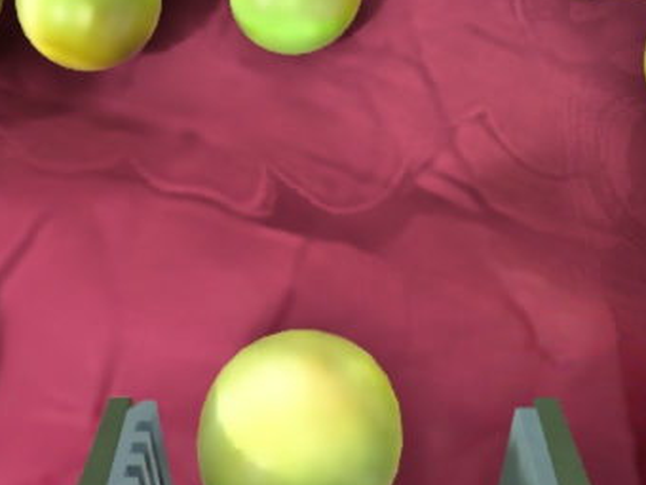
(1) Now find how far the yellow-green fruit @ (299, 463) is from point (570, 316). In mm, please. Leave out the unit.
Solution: 83
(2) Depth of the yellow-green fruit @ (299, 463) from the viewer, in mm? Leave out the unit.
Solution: 113
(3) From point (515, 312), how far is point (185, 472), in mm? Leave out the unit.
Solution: 76
